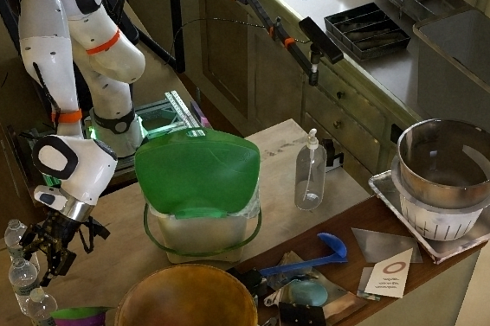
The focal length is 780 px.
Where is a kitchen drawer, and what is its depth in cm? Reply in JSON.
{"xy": [353, 98], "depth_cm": 273.6}
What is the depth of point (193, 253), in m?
1.935
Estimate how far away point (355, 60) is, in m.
2.672
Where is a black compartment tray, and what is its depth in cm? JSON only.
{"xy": [357, 33], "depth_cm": 272.3}
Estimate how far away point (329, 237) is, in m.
1.823
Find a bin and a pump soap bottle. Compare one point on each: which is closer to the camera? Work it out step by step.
Bin: pixel (199, 193), depth ~ 174.8 cm
Pump soap bottle: pixel (312, 178), depth ~ 206.9 cm
Comparison: 174.8 < 206.9
Closer: bin
